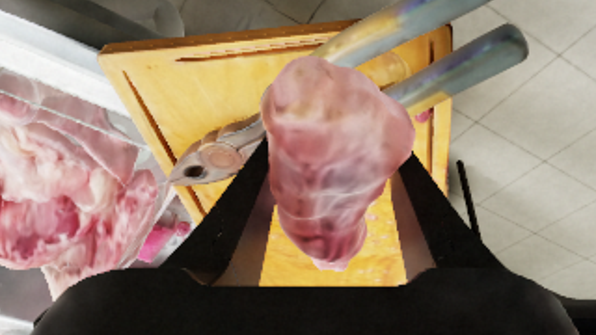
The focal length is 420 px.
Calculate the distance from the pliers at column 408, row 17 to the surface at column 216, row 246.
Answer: 0.116 metres.
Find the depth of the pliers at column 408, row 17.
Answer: 0.163 metres.
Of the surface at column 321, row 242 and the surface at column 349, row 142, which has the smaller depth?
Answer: The surface at column 349, row 142.
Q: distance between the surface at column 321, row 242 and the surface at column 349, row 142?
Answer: 0.047 metres.
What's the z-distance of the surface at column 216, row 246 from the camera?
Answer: 0.110 metres.
